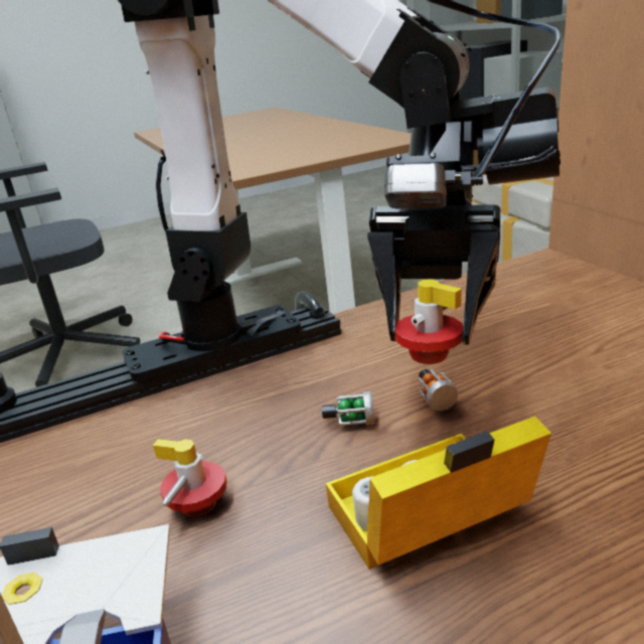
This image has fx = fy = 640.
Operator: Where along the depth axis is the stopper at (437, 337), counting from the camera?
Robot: The stopper at (437, 337) sits about 47 cm away.
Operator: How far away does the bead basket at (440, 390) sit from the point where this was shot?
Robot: 59 cm or so.
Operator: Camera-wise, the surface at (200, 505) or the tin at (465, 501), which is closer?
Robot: The tin at (465, 501).
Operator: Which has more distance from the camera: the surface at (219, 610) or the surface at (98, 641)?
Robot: That's the surface at (219, 610).
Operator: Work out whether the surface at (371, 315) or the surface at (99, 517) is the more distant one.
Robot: It would be the surface at (371, 315).
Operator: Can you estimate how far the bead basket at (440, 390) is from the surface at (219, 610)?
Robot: Around 28 cm.
